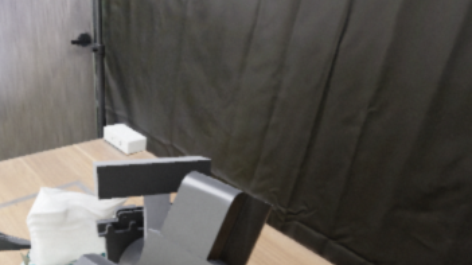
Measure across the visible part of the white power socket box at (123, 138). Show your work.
True span ≈ 15.9 cm
Opposite edges: (103, 126), (143, 150)
Span in the image = √((143 - 103)² + (150 - 126)²) = 47 px
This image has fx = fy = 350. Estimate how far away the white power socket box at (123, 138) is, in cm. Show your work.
Depth = focal length × true span / span in the image = 350 × 15.9 / 47 = 118.4 cm
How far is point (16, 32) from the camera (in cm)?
192.6
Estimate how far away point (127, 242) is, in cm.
30.4
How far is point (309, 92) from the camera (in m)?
0.683
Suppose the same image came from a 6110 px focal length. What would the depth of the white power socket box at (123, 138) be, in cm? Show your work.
Depth = focal length × true span / span in the image = 6110 × 15.9 / 47 = 2067.0 cm
